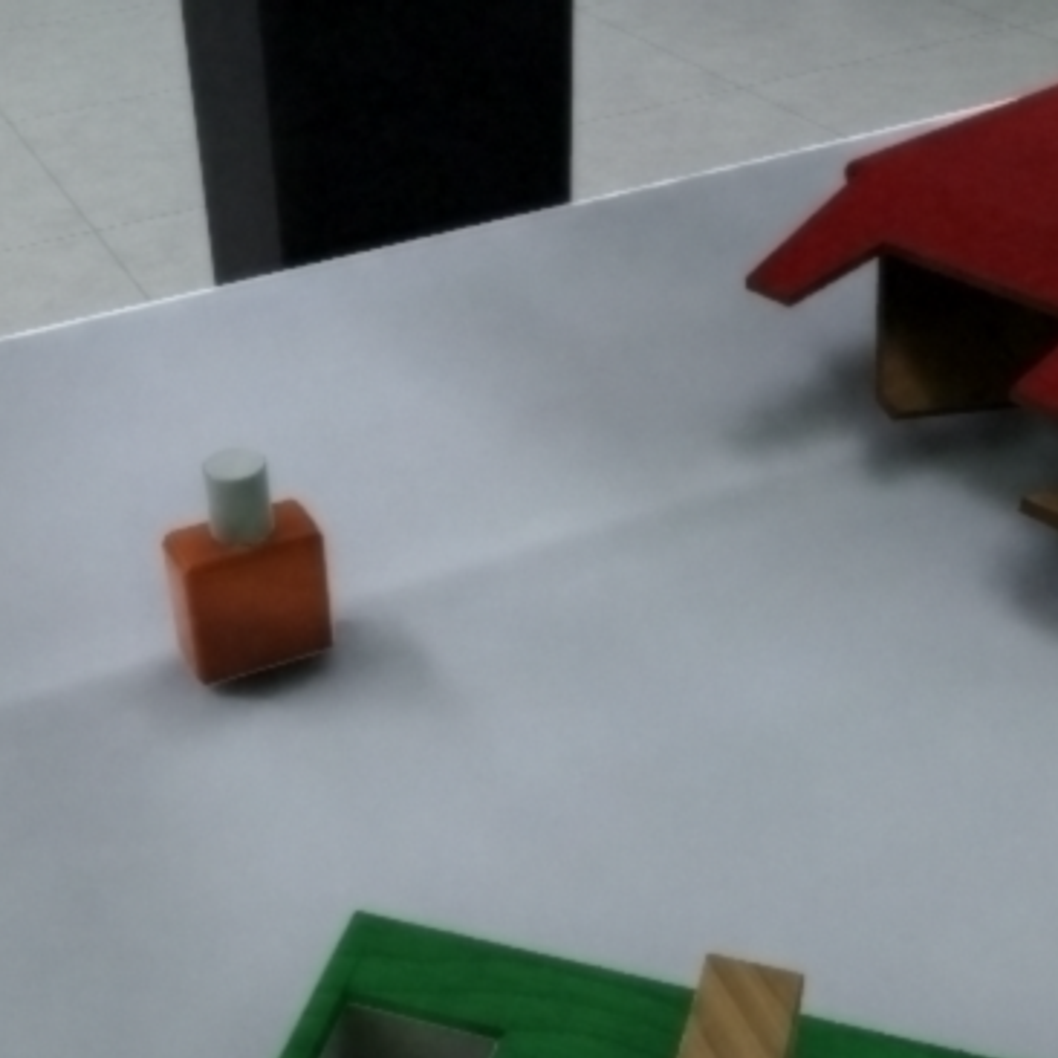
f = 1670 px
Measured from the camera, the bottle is 26 centimeters away.
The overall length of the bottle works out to 4 centimeters.
